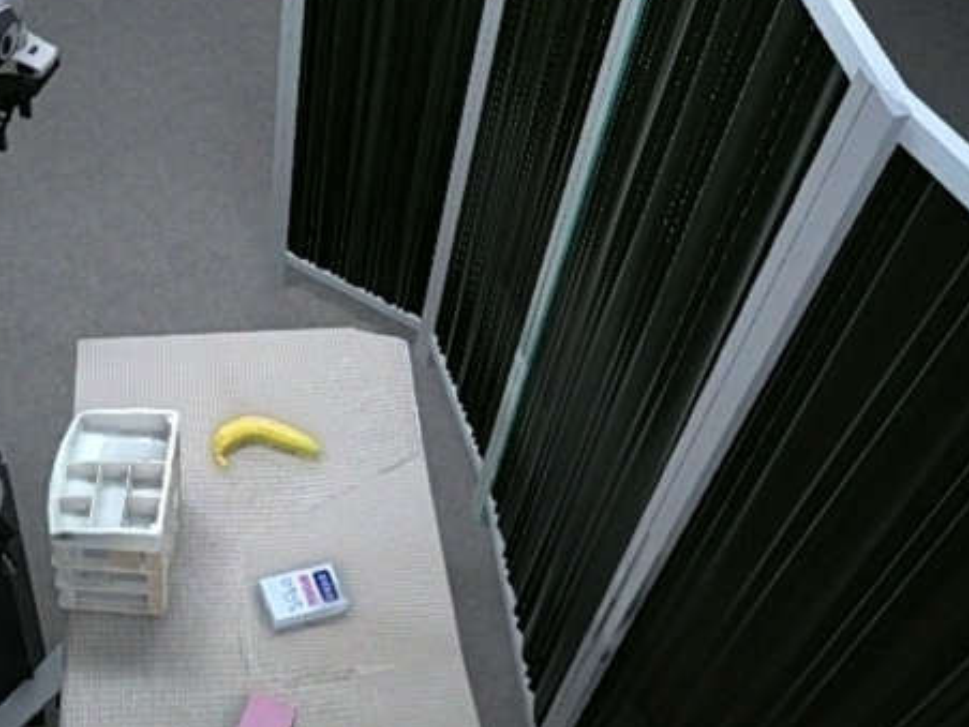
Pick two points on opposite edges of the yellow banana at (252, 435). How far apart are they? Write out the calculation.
True size ≈ 15.2 cm
Opposite edges: (214, 436), (304, 434)
Apparent size = √((304 − 214)² + (436 − 434)²) = 90 px
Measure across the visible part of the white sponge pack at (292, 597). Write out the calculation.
True size ≈ 14.1 cm
Opposite edges: (257, 608), (344, 583)
Apparent size = √((344 − 257)² + (608 − 583)²) = 91 px
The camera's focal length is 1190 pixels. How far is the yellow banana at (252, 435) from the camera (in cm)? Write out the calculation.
Depth = focal length × true size / apparent size = 1190 × 15.2 / 90 = 201.0 cm
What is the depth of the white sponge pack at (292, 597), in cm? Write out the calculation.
Depth = focal length × true size / apparent size = 1190 × 14.1 / 91 = 184.4 cm
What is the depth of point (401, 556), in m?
1.932
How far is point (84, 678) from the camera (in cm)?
174.9
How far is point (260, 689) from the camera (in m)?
1.760
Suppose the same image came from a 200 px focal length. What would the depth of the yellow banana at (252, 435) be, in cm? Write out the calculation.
Depth = focal length × true size / apparent size = 200 × 15.2 / 90 = 33.8 cm
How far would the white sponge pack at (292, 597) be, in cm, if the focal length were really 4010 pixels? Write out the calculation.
Depth = focal length × true size / apparent size = 4010 × 14.1 / 91 = 621.3 cm
